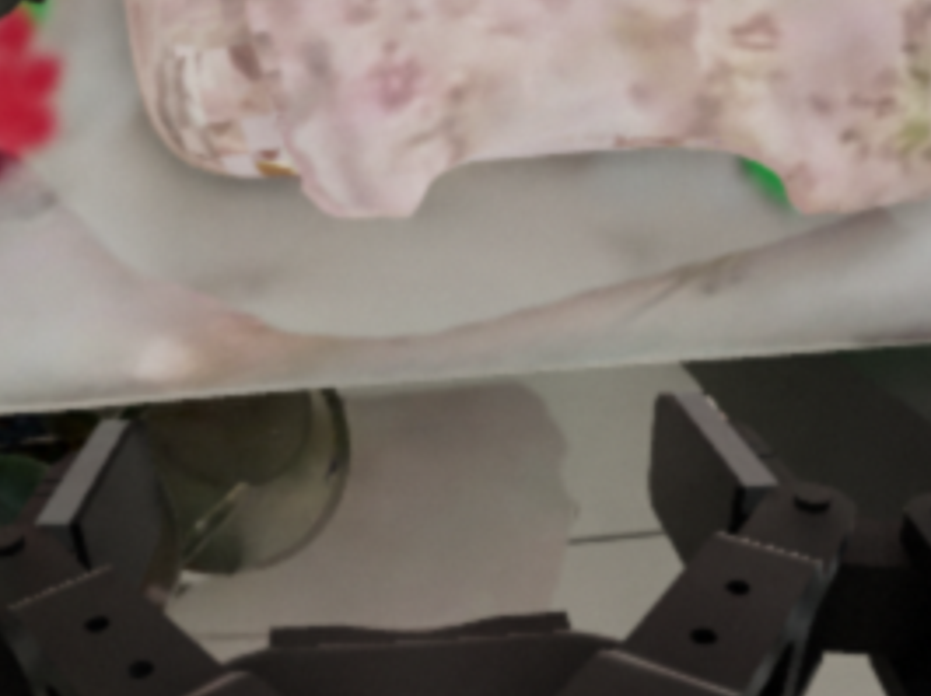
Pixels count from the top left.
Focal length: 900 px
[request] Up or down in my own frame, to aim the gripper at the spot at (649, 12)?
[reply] up
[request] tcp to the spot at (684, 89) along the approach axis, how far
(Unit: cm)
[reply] 13.2 cm
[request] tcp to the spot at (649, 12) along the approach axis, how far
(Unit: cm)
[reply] 13.4 cm
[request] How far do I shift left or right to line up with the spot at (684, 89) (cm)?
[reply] right by 9.2 cm
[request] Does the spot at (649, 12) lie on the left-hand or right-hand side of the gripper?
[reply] right
